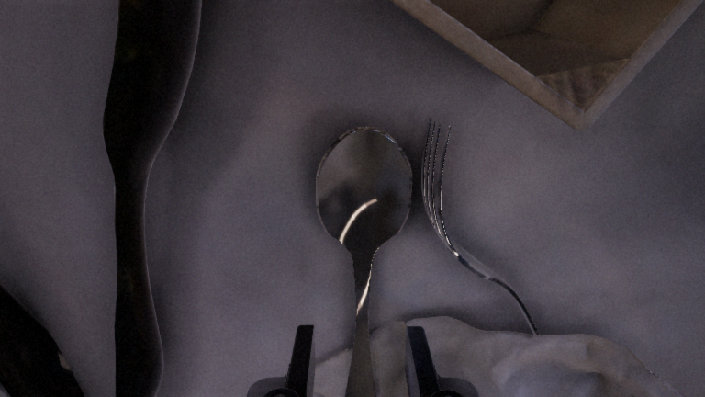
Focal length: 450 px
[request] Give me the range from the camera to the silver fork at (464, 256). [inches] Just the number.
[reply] 7.2
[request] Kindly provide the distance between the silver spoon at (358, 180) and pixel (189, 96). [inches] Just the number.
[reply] 2.8
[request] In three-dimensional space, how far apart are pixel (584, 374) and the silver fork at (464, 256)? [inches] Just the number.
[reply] 3.5
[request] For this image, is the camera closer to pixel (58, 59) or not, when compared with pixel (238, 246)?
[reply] Yep.
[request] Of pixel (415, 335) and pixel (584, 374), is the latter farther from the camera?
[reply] Yep.
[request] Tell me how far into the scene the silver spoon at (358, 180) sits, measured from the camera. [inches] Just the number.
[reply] 6.9
